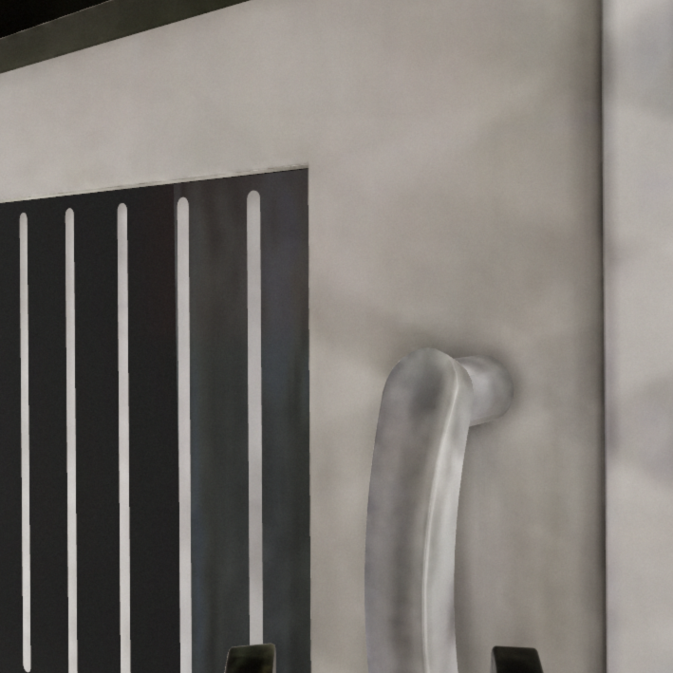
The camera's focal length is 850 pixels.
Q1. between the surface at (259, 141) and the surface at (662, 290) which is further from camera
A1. the surface at (259, 141)

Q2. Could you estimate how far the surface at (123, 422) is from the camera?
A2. 28.8 centimeters

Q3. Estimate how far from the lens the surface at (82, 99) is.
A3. 28.3 centimeters

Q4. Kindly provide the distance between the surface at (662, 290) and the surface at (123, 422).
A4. 18.9 centimeters

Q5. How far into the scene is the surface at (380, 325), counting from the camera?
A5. 20.7 centimeters

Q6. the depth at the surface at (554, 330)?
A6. 17.7 centimeters

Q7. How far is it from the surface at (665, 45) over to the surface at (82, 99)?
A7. 19.7 centimeters

